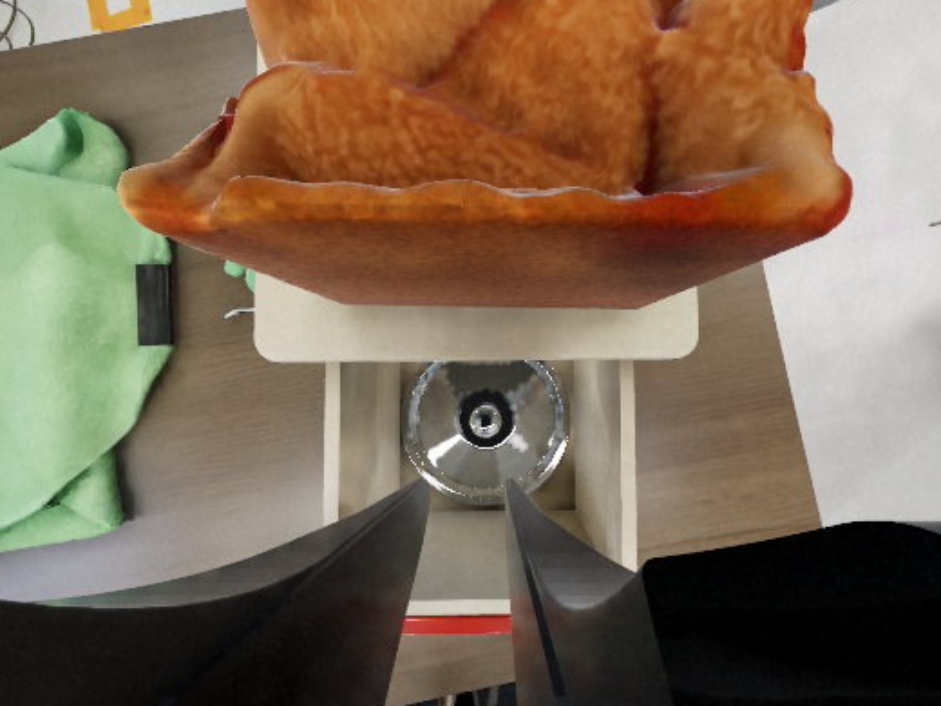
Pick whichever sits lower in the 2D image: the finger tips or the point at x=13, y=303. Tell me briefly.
The finger tips are lower in the 2D image.
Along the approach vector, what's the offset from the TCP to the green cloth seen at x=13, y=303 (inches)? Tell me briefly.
Approx. 4.5 inches.
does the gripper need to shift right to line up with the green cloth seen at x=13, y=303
no
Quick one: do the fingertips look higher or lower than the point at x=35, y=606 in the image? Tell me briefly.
In the image, the fingertips appear higher than the point at x=35, y=606.
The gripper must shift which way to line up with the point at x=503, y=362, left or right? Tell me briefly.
From what I can see, right.
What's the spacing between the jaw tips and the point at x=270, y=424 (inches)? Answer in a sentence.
Distance is 6.7 inches.
